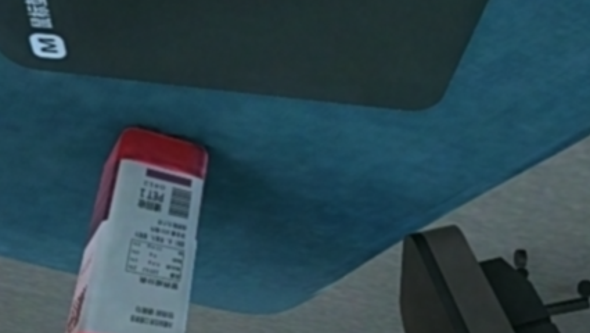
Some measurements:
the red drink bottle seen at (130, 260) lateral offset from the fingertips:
left: 5.4 inches
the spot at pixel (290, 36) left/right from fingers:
left: 1.8 inches
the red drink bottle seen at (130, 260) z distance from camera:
16.0 inches
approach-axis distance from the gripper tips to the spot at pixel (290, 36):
10.2 inches
